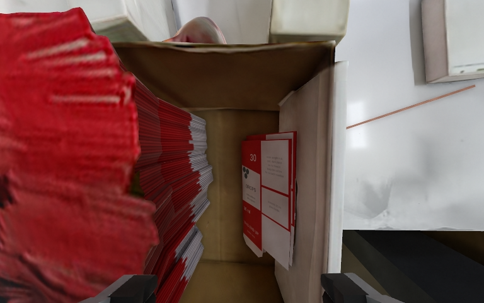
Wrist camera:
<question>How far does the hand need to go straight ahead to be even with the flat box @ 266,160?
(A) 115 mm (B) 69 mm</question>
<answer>(A) 115 mm</answer>
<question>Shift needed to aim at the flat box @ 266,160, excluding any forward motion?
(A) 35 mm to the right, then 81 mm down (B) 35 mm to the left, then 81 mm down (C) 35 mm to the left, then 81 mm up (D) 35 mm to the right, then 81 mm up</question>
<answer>(D) 35 mm to the right, then 81 mm up</answer>
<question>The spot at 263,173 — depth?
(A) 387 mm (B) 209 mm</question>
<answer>(B) 209 mm</answer>
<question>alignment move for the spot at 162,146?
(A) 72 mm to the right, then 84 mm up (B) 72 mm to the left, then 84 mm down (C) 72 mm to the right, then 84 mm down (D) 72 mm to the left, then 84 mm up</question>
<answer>(D) 72 mm to the left, then 84 mm up</answer>
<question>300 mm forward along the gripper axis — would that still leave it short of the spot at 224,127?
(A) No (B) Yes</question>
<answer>(A) No</answer>
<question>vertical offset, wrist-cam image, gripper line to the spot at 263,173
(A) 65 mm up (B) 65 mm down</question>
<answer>(A) 65 mm up</answer>
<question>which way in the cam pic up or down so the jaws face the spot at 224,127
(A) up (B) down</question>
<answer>(A) up</answer>
